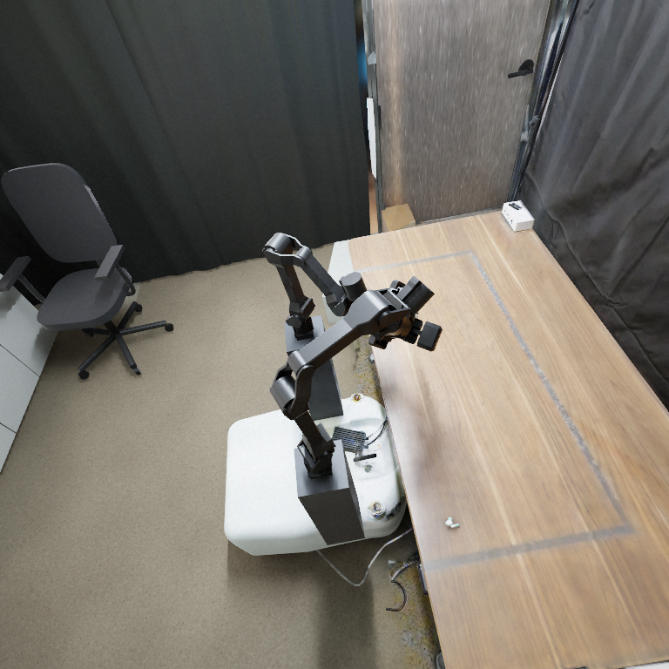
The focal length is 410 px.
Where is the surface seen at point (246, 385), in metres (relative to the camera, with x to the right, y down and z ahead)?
(-0.524, 0.302, 2.446)

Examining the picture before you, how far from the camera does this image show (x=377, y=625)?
1.62 meters

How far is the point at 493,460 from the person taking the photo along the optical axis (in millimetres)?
1091

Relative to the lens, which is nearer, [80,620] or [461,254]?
[461,254]

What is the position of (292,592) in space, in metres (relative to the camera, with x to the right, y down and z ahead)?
(-0.177, 1.083, 1.731)

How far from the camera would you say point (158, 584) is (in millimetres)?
1828

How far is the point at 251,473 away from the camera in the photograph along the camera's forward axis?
1.70 meters

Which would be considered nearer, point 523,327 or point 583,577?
point 583,577

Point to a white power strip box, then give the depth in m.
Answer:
(510, 209), 1.674 m

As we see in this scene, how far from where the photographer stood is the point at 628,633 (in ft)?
2.73

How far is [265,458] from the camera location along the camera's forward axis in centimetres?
172.9

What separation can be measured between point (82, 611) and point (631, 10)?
2901mm

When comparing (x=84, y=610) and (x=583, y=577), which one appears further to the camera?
(x=84, y=610)

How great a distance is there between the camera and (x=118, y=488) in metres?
2.15

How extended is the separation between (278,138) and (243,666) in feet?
8.69

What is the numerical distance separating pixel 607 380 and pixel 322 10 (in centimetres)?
213.5

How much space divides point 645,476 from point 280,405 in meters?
0.92

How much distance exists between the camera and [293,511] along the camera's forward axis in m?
1.57
